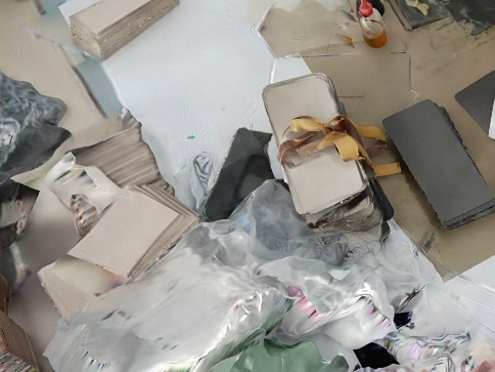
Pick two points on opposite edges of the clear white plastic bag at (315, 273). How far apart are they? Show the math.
True size ~ 23.0 cm
Opposite edges: (284, 334), (339, 230)
Size in pixels = sqrt((339 - 284)**2 + (334 - 230)**2) = 118 px
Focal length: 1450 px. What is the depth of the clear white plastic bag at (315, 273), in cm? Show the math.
Distance from the camera = focal length * true size / size in pixels = 1450 * 23.0 / 118 = 282.6 cm
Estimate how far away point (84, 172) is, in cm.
289.0
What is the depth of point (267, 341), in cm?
266.8
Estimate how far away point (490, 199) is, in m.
2.82
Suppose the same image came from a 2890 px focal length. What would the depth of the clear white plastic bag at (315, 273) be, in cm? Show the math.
Distance from the camera = focal length * true size / size in pixels = 2890 * 23.0 / 118 = 563.3 cm
